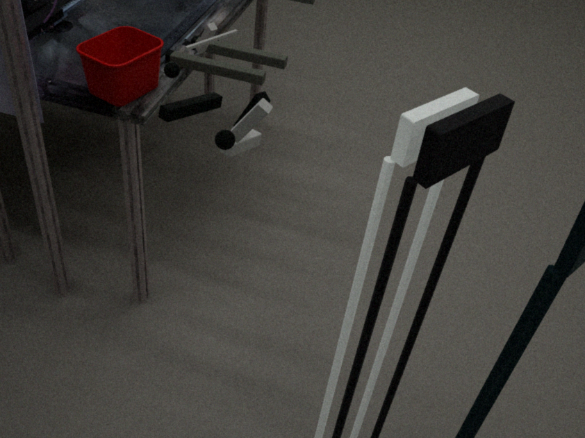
Query: How far back from the lens is the red plastic tub? Round it. Answer in a sentence.
Result: I'd estimate 1.5 m.
Query: Estimate the red plastic tub's real width, not how big it looks in the image. Round it. Tell me briefly.
Result: The red plastic tub: about 0.2 m.
